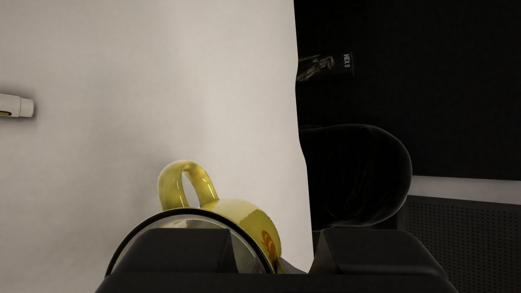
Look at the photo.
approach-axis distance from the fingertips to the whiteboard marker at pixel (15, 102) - 4.2 cm
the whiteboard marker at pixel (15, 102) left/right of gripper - Left
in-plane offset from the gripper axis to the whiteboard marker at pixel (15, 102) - Left: 17.3 cm, up: 9.7 cm
